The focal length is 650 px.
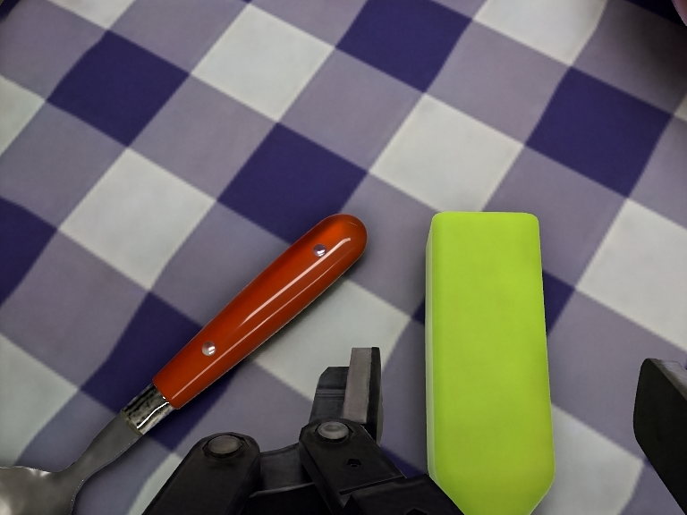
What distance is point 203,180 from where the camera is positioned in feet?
0.821

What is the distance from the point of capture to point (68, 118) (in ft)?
0.859

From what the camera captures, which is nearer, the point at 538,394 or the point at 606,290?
the point at 538,394

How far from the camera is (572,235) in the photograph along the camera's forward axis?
0.236 m

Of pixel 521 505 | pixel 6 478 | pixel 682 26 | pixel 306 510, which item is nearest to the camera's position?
pixel 306 510

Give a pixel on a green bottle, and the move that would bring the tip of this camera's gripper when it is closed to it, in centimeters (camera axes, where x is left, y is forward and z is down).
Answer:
[465, 341], offset (0.4, 2.7, -0.6)

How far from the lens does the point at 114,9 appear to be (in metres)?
0.278

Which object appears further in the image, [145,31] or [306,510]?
[145,31]

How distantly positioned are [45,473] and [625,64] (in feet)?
0.853

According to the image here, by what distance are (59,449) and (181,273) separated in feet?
0.236

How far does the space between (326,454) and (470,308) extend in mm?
96

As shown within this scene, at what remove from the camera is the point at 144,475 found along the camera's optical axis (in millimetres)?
216

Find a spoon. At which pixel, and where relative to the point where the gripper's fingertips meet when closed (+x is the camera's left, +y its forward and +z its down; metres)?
(186, 373), offset (0.092, 0.052, 0.008)

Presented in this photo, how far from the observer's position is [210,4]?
0.277 m

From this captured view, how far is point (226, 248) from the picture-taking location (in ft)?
0.790

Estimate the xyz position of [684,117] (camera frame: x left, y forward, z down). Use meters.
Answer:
(-0.130, 0.249, -0.053)

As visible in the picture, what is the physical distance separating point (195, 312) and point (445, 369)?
0.310ft

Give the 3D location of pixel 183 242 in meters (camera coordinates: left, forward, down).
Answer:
(0.059, 0.242, -0.005)

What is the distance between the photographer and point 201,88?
0.864 feet
